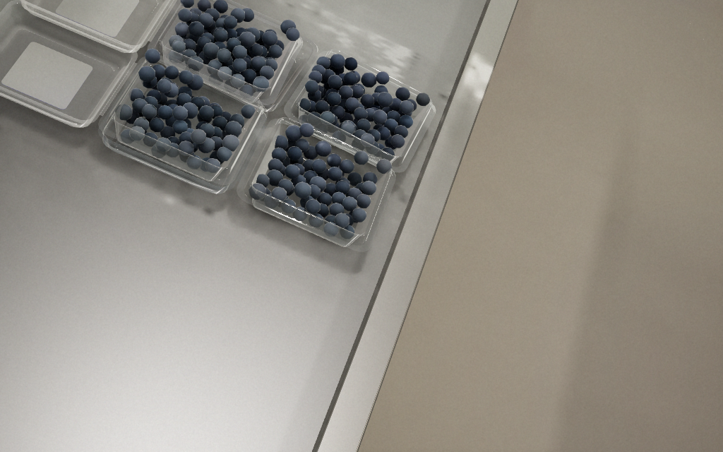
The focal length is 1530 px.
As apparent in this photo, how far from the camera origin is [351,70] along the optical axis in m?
1.413

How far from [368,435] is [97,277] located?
116.8 centimetres

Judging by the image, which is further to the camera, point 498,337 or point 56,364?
point 498,337

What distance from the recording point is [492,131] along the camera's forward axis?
9.483 feet

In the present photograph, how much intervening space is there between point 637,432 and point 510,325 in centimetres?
27.1

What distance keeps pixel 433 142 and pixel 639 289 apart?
1417mm

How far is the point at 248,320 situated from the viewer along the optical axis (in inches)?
46.71

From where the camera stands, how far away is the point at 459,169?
109.44 inches

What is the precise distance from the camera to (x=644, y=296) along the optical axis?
2.715 meters

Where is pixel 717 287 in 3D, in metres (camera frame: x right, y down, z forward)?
(0.653, 0.113, 2.802)

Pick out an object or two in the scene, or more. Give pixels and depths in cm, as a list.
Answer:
- blueberries (381, 108): 141.5 cm

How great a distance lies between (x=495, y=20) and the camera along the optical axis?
60.37 inches

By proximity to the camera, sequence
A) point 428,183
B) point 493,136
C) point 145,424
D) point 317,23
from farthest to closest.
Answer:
point 493,136 → point 317,23 → point 428,183 → point 145,424

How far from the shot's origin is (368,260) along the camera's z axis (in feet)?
4.192

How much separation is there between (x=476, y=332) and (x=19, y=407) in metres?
1.510

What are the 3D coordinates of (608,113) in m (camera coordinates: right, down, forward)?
(0.495, -0.226, 3.062)

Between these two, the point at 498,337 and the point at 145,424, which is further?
the point at 498,337

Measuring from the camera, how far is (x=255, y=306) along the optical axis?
1.199 meters
